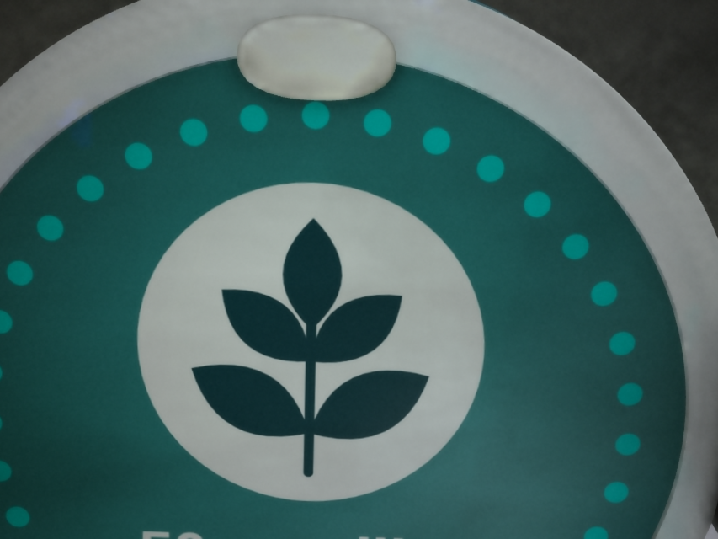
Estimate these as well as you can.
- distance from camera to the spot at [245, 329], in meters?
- 0.084 meters
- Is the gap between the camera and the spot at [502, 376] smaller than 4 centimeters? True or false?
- False
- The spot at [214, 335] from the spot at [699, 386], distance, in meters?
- 0.042 meters
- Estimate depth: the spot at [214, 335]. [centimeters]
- 8.4 centimeters
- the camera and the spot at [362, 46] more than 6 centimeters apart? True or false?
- True
